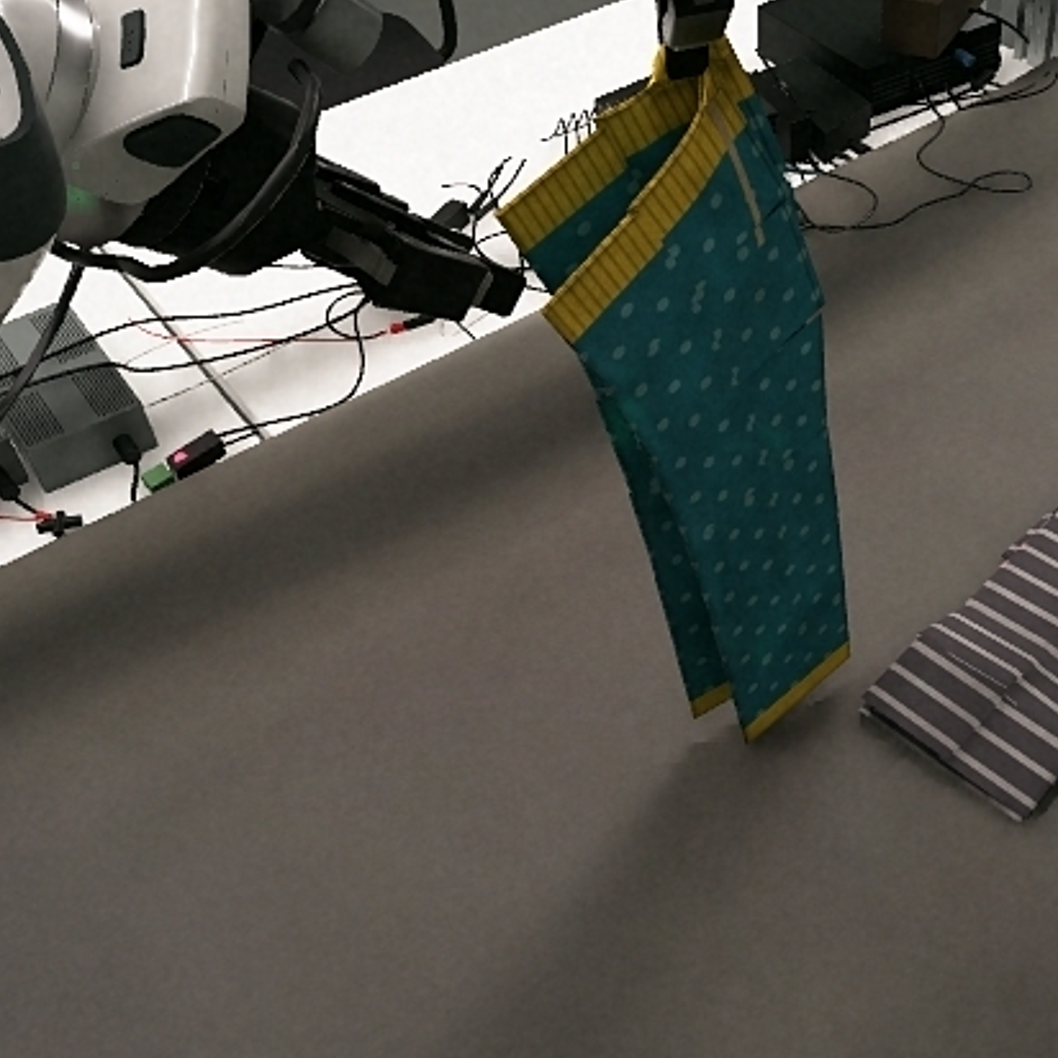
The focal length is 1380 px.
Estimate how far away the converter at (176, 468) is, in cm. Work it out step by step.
Real span ≈ 8.7 cm
Edges: (146, 487), (223, 439)
Apparent span = sqrt((223 - 146)^2 + (487 - 439)^2) = 91 px
Depth = focal length * real span / apparent span = 1380 * 8.7 / 91 = 131.9 cm
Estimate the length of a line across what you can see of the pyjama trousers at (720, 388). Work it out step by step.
Real span ≈ 14.6 cm
Edges: (608, 433), (823, 348)
Apparent span = sqrt((823 - 608)^2 + (433 - 348)^2) = 231 px
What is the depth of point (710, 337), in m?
0.795
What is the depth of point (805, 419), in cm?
89.8
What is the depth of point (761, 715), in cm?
106.0
